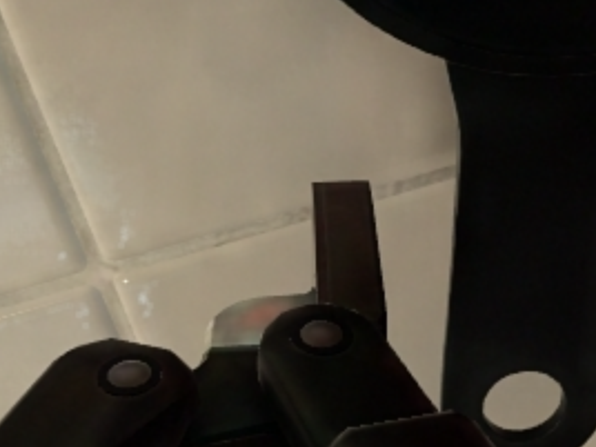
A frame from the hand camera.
Of pixel (127, 94) and pixel (519, 136), the camera is closer to pixel (519, 136).
Of pixel (457, 105) and pixel (5, 339), the camera is closer to pixel (457, 105).
The segment joining pixel (519, 136) and pixel (156, 196) has a length of 85 millimeters.
From where the picture was taken, pixel (203, 87) is about 223 millimeters away.
The straight-line distance between pixel (203, 87) and pixel (127, 94) is 13 millimeters.
As far as I can tell, pixel (156, 196) is 231 millimeters from the camera.
